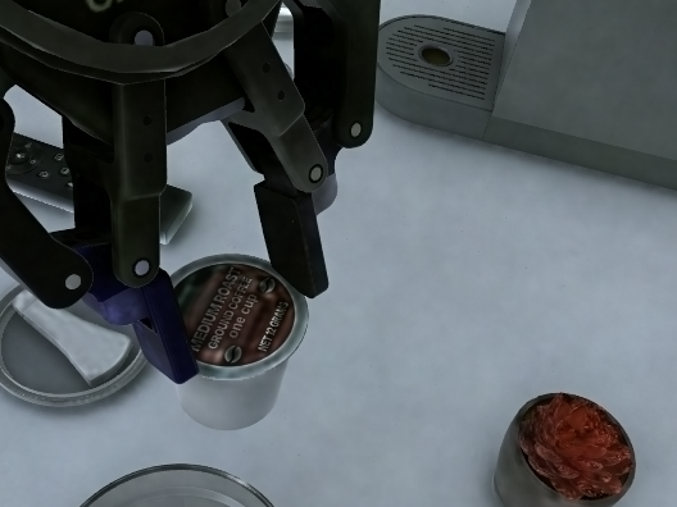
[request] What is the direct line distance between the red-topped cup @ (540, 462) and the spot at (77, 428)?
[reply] approximately 23.4 cm
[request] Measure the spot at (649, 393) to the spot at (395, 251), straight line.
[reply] approximately 17.6 cm
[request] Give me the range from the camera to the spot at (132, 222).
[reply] approximately 20.2 cm
